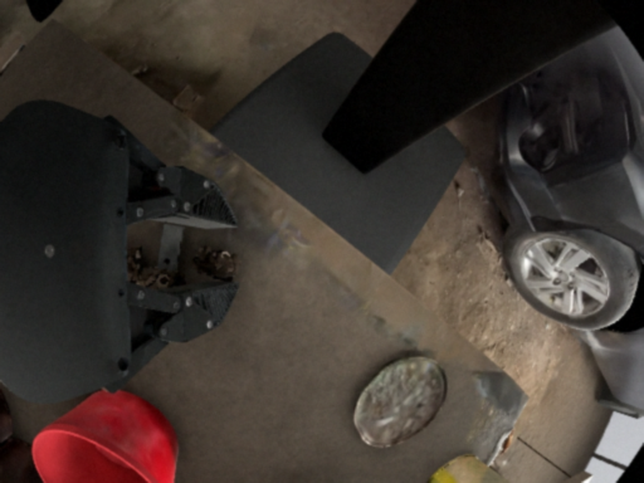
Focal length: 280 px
Input: what is distance between the spot at [537, 98] and the grey bracket @ [171, 242]
Output: 848 millimeters.
Input: what is distance between the spot at [383, 196] and the spot at [278, 9]
Output: 952 millimeters.
Input: what is distance between the spot at [115, 135] and the spot at [395, 128]
Output: 459 millimeters.
Input: what is distance between the spot at [96, 439] and the spot at [478, 301]
Output: 1292 millimeters.
